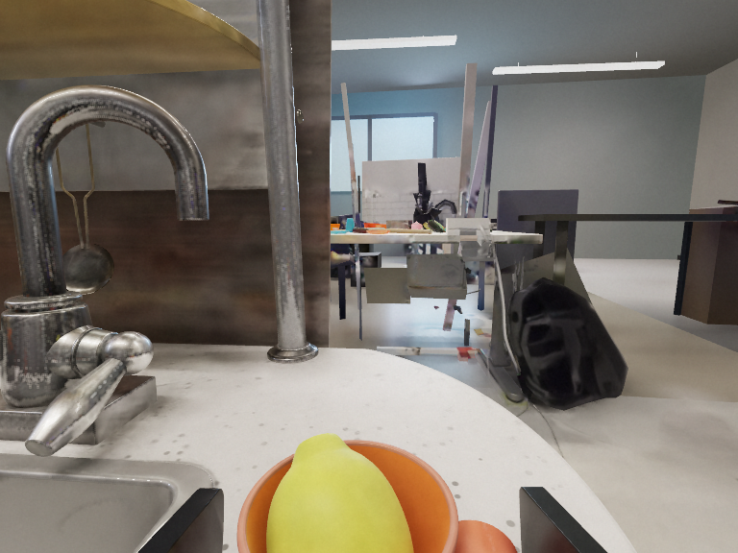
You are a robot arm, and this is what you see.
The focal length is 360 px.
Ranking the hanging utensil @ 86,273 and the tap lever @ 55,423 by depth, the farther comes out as the hanging utensil.
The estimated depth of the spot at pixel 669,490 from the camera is 93 centimetres.
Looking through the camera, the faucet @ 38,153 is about 20 centimetres away.
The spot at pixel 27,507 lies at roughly 17 centimetres from the camera.
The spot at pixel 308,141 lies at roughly 32 centimetres from the camera.
